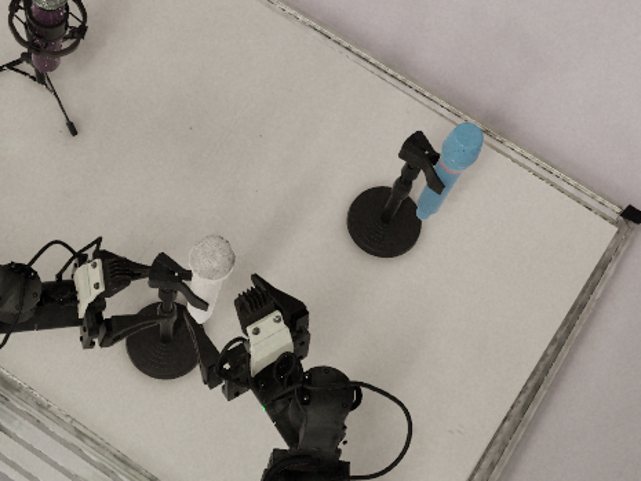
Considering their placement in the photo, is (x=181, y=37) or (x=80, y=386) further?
(x=181, y=37)

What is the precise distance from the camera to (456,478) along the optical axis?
4.911 feet

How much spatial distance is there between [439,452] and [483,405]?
0.311ft

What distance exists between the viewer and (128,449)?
1.446m

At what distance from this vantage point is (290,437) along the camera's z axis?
3.625 feet

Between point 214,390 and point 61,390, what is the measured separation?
0.208 metres

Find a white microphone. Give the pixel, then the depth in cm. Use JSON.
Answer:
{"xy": [211, 251], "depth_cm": 113.7}

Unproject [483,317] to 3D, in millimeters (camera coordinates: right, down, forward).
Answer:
(235, 112, 1590)

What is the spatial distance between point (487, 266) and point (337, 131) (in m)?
0.304

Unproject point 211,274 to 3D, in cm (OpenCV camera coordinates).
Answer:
(-11.5, 3.6, 114.7)

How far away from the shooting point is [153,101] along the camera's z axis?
164.3 cm

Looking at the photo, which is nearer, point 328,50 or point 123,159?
point 123,159

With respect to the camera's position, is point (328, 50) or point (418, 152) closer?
point (418, 152)

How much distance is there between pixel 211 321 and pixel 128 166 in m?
0.268

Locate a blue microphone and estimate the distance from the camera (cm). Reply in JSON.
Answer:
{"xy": [456, 156], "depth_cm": 130.9}

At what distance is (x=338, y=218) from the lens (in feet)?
5.299

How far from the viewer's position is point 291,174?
1631 mm

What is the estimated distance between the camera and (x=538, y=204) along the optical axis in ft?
5.483

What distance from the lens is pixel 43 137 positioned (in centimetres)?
159.6
